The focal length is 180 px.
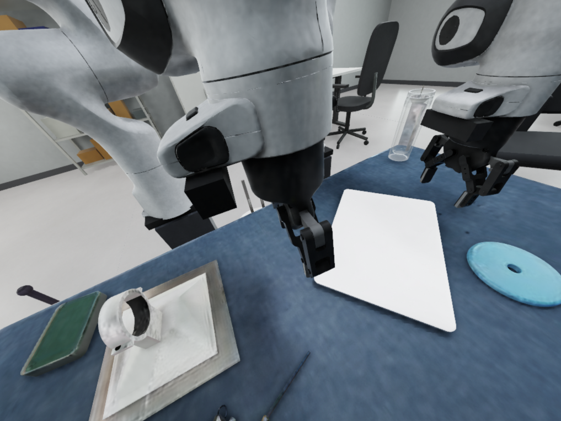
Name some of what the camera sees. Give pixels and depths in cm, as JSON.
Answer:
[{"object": "clear cylinder", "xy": [413, 117], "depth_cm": 50.3}, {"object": "blue round disc", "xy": [545, 280], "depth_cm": 27.6}, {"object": "white rectangular slab", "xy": [368, 238], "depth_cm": 36.9}, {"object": "square plate", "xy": [172, 330], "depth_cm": 27.7}]

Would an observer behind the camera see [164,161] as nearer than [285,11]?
No

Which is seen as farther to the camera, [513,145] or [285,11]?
[513,145]

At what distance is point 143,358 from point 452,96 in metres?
0.60

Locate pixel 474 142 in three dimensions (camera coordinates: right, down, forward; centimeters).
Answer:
(31.5, -11.1, 28.7)

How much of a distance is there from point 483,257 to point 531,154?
120.9 centimetres

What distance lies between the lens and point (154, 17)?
96 mm

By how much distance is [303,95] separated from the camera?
0.10 m

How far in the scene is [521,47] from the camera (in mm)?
218

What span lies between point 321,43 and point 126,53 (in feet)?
0.47

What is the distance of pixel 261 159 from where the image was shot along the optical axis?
13.0cm

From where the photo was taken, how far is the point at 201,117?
10.3cm

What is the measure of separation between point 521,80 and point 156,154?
2.104 ft

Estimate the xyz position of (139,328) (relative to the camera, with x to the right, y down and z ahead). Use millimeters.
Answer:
(-202, 168, 255)

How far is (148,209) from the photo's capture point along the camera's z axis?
1.634 ft

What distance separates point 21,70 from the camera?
10.38 inches

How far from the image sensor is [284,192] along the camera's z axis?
14.8 centimetres
